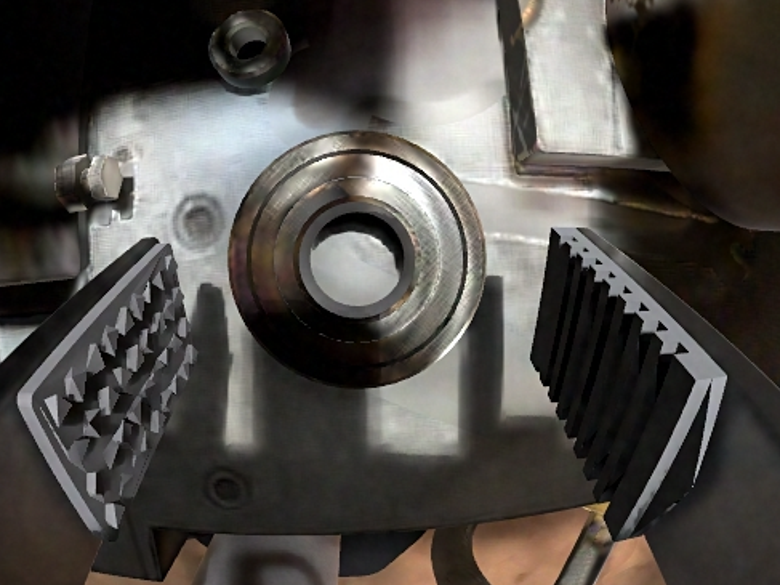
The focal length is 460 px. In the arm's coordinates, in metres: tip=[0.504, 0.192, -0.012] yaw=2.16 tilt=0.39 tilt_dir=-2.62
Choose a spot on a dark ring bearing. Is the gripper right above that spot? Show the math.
Dark ring bearing: pixel (383, 170)
Spot straight below the gripper: (363, 285)
Gap right in the picture: about 0.004 m
Gap up in the picture: about 0.022 m
Picture right, in the arm's axes = (cos(yaw), sin(yaw)) = (cos(2.16), sin(2.16)) = (-0.556, 0.831)
Picture up, in the arm's axes = (-sin(yaw), cos(yaw)) = (-0.831, -0.556)
Move = gap right * picture right + gap up * picture up = 0.004 * (-0.556, 0.831) + 0.022 * (-0.831, -0.556) = (-0.021, -0.009) m
Target = tip + move = (0.504, 0.192) + (-0.021, -0.009) = (0.483, 0.183) m
Length of the move = sqrt((-0.021)^2 + (-0.009)^2) = 0.023 m
Lined up (within 0.02 m)? 0.023 >= 0.02, so no
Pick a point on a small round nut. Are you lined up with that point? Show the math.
Small round nut: pixel (266, 26)
Spot straight below the gripper: (363, 285)
Gap right in the picture: about -0.022 m
Gap up in the picture: about 0.061 m
Picture right, in the arm's axes = (cos(yaw), sin(yaw)) = (cos(2.16), sin(2.16)) = (-0.556, 0.831)
Picture up, in the arm's axes = (-sin(yaw), cos(yaw)) = (-0.831, -0.556)
Move = gap right * picture right + gap up * picture up = -0.022 * (-0.556, 0.831) + 0.061 * (-0.831, -0.556) = (-0.038, -0.052) m
Target = tip + move = (0.504, 0.192) + (-0.038, -0.052) = (0.466, 0.140) m
Length of the move = sqrt((-0.038)^2 + (-0.052)^2) = 0.064 m
Lined up (within 0.02 m)? 0.064 >= 0.02, so no
